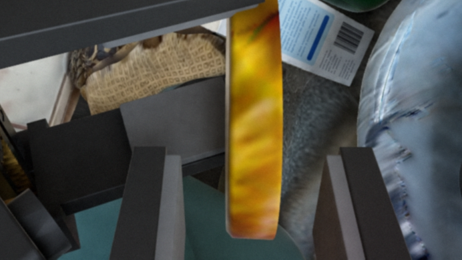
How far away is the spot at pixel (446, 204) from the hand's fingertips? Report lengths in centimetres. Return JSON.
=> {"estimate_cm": 19.4}
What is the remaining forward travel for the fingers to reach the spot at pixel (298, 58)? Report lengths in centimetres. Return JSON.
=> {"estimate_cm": 27.9}
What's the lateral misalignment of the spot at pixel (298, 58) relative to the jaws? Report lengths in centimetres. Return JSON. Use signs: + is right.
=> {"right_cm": 5.7}
